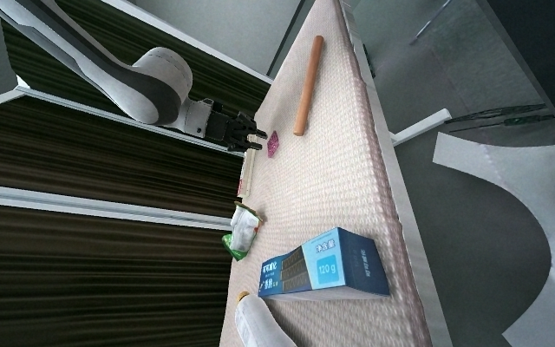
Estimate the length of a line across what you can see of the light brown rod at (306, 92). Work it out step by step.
Physical size ≈ 24.2 cm
Opposite edges: (297, 136), (320, 35)
Size in the image = √((320 − 297)² + (136 − 35)²) = 104 px
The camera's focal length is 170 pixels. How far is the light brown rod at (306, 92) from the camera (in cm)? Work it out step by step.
Depth = focal length × physical size / size in the image = 170 × 24.2 / 104 = 39.6 cm
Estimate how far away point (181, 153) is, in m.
0.92
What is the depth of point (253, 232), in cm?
47.1
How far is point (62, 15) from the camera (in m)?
0.22
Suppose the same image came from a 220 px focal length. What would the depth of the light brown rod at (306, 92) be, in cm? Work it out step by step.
Depth = focal length × physical size / size in the image = 220 × 24.2 / 104 = 51.2 cm
